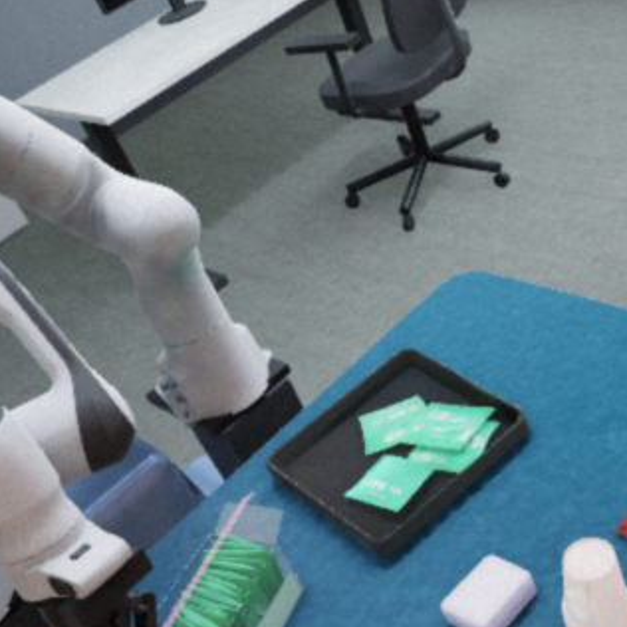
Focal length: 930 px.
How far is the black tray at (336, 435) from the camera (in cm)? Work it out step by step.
Physical size ~ 28.8 cm
Opposite edges: (321, 513), (470, 380)
Size in pixels = sqrt((470 - 321)**2 + (513 - 380)**2) = 200 px
Depth = focal length * physical size / size in pixels = 930 * 28.8 / 200 = 133.9 cm
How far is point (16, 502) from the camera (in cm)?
84.6
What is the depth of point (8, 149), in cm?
112.8
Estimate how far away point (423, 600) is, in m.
1.089
